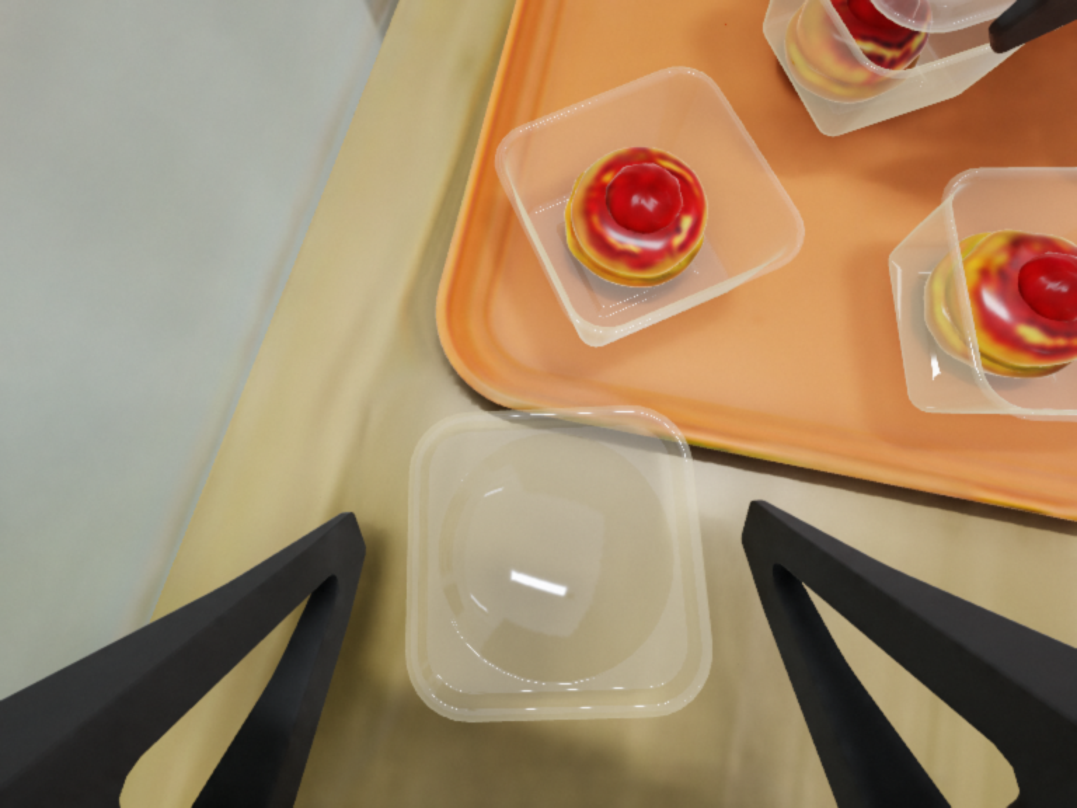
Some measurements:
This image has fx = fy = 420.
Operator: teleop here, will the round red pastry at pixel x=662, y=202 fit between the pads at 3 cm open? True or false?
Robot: False.
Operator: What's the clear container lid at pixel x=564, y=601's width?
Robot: 7.8 cm.
